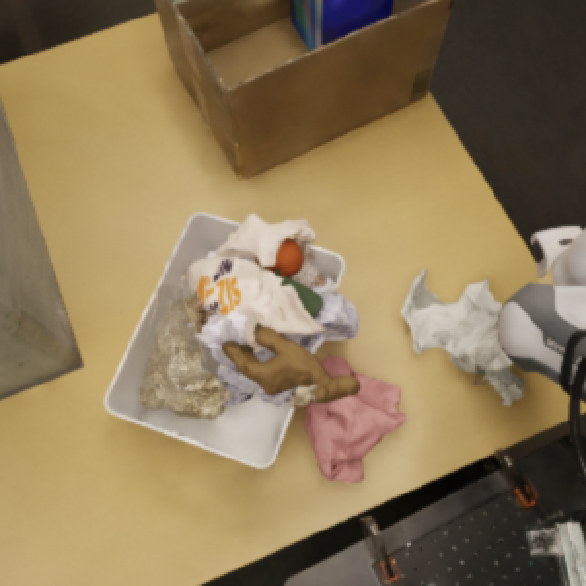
viewer distance to the white towel at column 470, row 339	39 inches
depth at the brown cardboard box at column 298, row 94	42 inches
the pale printed cloth at column 283, row 310 to the brown cardboard box at column 298, row 94 straight line	17 inches
3D dist the spot at column 209, row 376 to the spot at column 526, row 361	21 inches
the spot at column 265, row 129 camera distance	43 inches
the spot at column 273, row 109/the spot at column 291, row 261 closer to camera	the spot at column 291, row 261
depth of the pale printed cloth at column 283, row 310	35 inches
the spot at column 209, row 376 range from camera	37 inches
